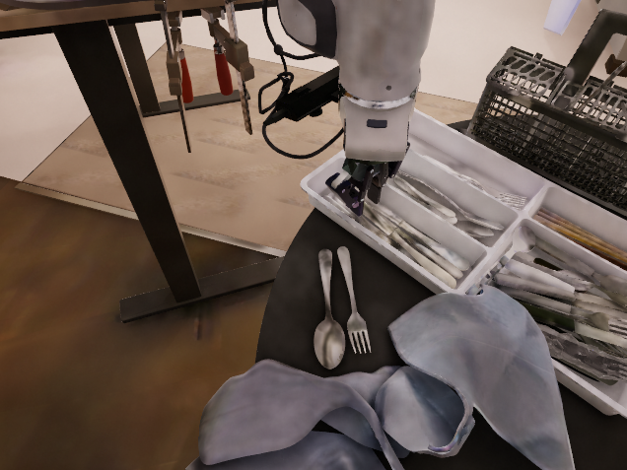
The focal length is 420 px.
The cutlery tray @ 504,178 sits 70.1cm from the camera.
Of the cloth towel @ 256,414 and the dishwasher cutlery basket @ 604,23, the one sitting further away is the dishwasher cutlery basket.
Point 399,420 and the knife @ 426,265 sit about 22.7cm from each other.
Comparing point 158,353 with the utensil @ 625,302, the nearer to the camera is the utensil @ 625,302.
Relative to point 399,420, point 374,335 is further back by 10.8cm.
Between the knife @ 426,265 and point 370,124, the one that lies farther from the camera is the knife @ 426,265.
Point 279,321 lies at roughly 54.3cm from the camera.
